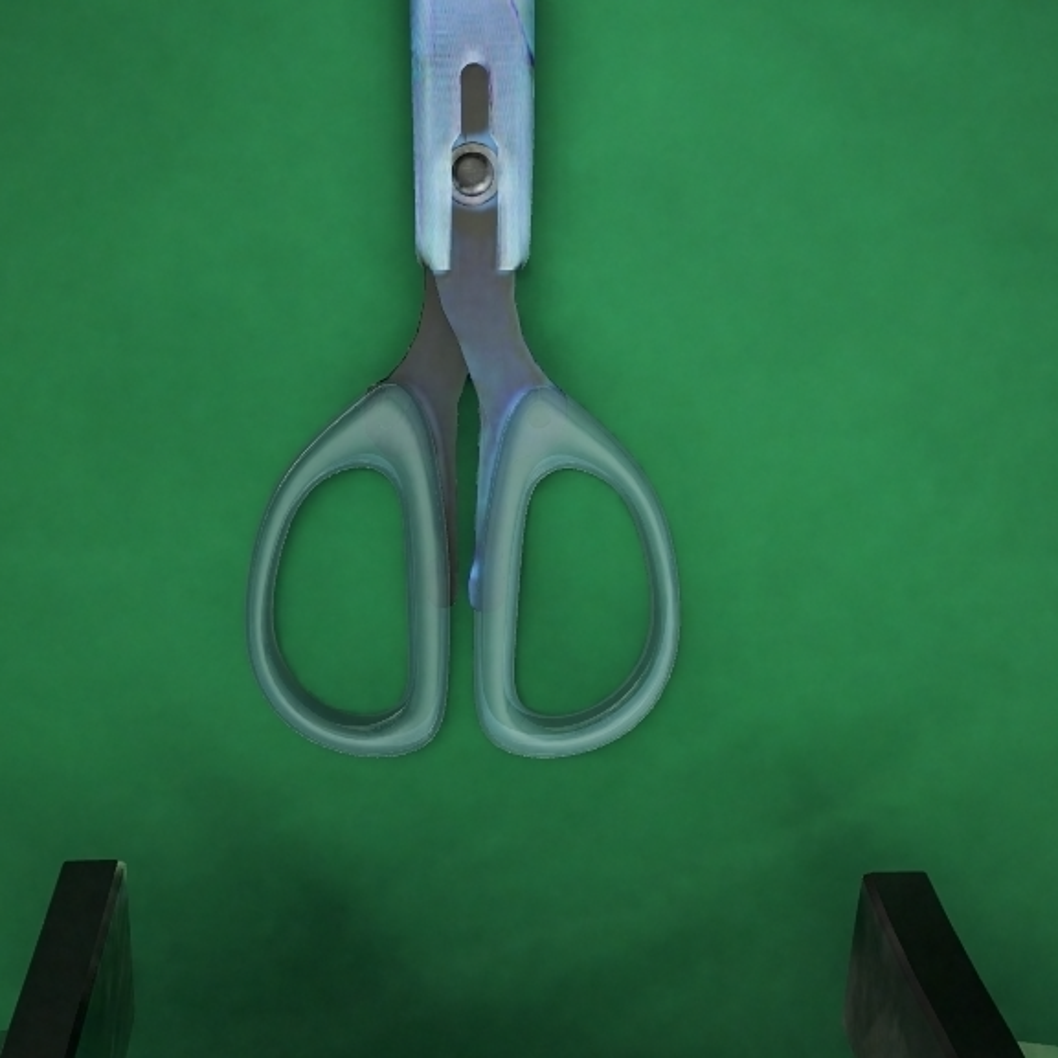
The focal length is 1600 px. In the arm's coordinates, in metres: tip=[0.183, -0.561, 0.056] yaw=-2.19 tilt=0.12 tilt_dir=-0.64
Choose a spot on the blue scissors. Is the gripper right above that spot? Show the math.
Blue scissors: at (467, 324)
Going straight down, the gripper lands at: (466, 703)
Gap right in the picture ≈ -0.001 m
Gap up in the picture ≈ 0.060 m
Picture right, in the arm's axes = (cos(yaw), sin(yaw)) = (cos(-2.19), sin(-2.19)) = (-0.580, -0.814)
Picture up, in the arm's axes = (-sin(yaw), cos(yaw)) = (0.814, -0.580)
Move = gap right × picture right + gap up × picture up = -0.001 × (-0.580, -0.814) + 0.060 × (0.814, -0.580) = (0.049, -0.034) m
New position = tip + move = (0.183, -0.561) + (0.049, -0.034) = (0.232, -0.595) m
Length of the move = √(0.049² + (-0.034)²) = 0.060 m
Lined up (within 0.02 m)? 0.060 ≥ 0.02, so no
